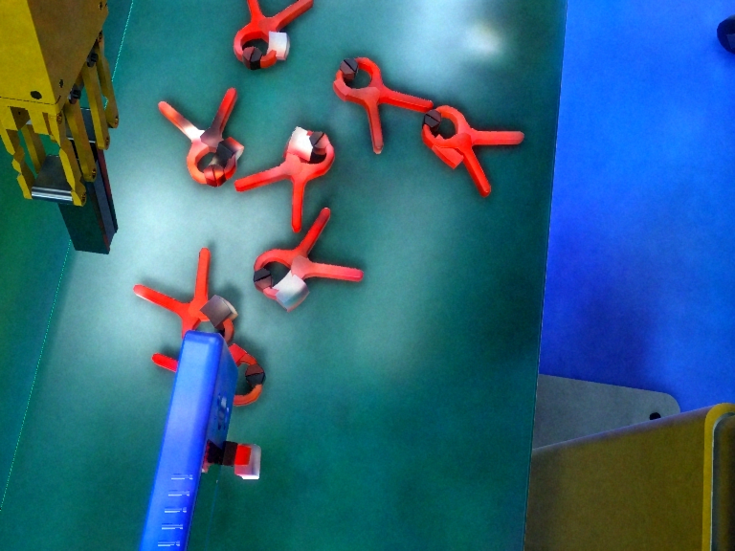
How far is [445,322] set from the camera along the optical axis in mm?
693

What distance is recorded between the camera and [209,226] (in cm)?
70.2

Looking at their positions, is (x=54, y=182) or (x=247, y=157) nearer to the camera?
(x=54, y=182)

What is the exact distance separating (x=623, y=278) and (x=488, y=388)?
0.83m

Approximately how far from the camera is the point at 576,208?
1.46 m

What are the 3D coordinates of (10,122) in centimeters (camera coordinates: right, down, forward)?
(-17.3, -7.4, 38.7)

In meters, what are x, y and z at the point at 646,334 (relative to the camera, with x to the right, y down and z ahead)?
(0.487, 0.103, 1.401)

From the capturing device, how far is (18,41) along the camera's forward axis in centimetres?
34.6

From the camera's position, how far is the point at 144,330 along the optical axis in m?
0.67

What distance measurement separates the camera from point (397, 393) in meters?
0.67

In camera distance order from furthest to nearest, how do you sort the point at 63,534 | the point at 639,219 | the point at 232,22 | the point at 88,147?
the point at 639,219 > the point at 232,22 > the point at 63,534 > the point at 88,147

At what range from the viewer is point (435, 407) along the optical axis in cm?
67.2

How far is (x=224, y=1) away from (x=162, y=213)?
22.1cm

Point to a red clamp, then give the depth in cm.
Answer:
(300, 270), 68.2 cm

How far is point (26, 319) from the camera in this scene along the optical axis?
669 mm

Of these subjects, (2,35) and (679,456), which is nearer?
(2,35)

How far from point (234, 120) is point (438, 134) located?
0.19 m

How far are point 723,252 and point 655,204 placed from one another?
5.87 inches
